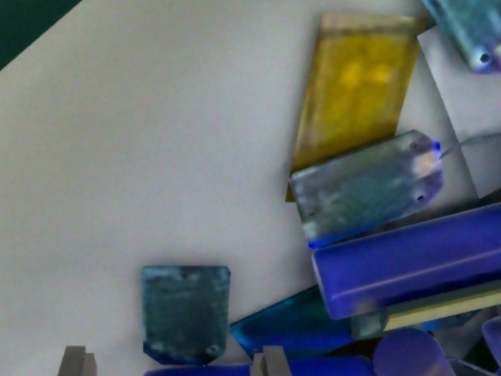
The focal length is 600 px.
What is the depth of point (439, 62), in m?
0.134
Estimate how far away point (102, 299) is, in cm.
17.3
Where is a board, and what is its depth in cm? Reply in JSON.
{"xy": [343, 193], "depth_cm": 14.8}
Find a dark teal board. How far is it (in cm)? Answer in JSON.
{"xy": [173, 316], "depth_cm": 17.2}
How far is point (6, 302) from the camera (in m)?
0.174
